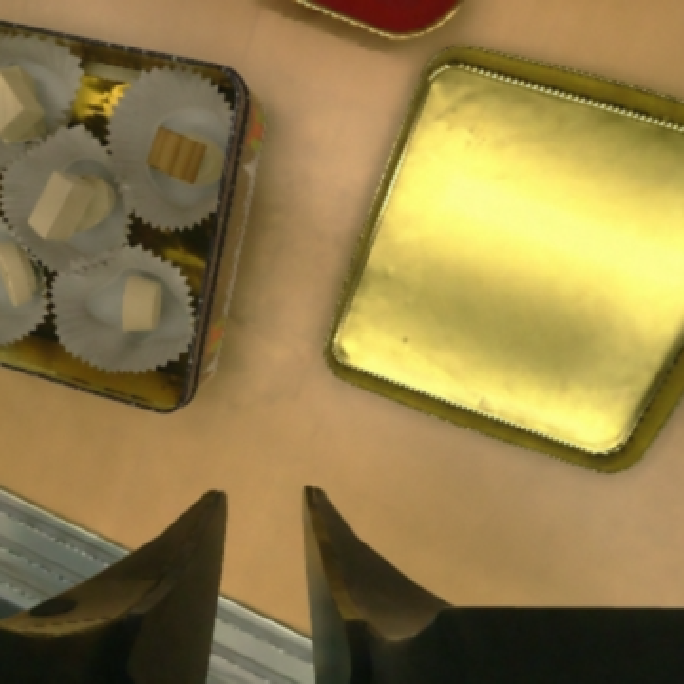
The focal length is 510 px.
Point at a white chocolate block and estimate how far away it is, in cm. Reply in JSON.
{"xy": [145, 291], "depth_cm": 28.4}
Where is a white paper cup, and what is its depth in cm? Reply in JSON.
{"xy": [86, 335], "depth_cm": 30.2}
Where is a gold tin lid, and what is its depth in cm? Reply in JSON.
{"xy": [588, 251], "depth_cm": 26.0}
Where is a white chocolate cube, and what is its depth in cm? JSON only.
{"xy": [8, 94], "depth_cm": 26.3}
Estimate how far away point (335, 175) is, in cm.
27.6
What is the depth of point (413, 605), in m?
0.072
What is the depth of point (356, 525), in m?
0.322
